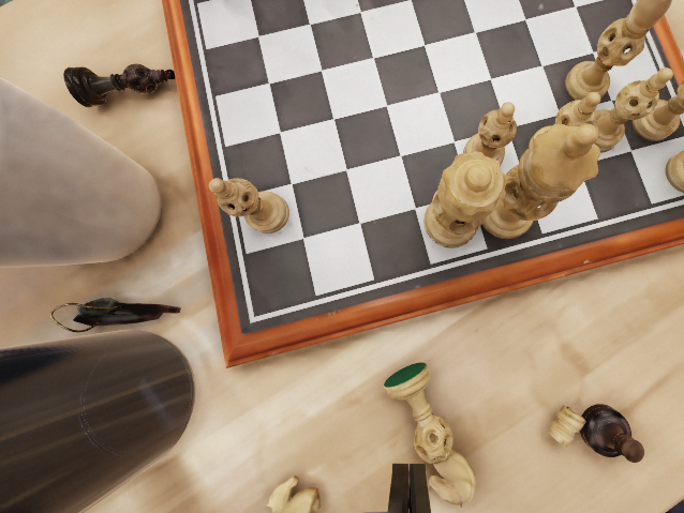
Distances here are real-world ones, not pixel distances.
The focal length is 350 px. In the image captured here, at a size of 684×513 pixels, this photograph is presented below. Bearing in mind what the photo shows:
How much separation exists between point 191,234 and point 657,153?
0.34 meters

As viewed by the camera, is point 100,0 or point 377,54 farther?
point 100,0

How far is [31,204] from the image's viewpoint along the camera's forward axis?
0.651ft

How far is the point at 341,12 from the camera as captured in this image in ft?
0.85

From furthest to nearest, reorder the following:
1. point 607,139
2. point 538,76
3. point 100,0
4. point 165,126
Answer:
1. point 100,0
2. point 165,126
3. point 538,76
4. point 607,139

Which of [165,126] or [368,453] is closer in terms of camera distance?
[368,453]

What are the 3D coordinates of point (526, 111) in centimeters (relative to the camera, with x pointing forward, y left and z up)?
(22.2, -13.6, 10.5)

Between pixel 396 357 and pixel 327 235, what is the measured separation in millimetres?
98

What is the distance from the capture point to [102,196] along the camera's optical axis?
233mm

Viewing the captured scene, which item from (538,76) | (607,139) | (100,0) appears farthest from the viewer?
(100,0)

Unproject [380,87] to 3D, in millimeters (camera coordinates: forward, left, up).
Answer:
(246, -33, 125)

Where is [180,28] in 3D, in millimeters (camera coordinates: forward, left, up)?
(282, 114, 174)

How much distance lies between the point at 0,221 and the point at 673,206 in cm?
37.6

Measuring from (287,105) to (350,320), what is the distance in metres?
0.16

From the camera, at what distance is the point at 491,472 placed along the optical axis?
8.97 inches

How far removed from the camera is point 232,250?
257mm

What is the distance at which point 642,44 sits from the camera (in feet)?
0.53

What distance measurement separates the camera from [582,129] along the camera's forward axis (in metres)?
0.10

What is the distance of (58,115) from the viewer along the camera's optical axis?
0.713 ft

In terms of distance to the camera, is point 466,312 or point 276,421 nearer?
point 466,312

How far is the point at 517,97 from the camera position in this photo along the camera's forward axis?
8.82 inches

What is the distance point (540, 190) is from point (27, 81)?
1.311 ft
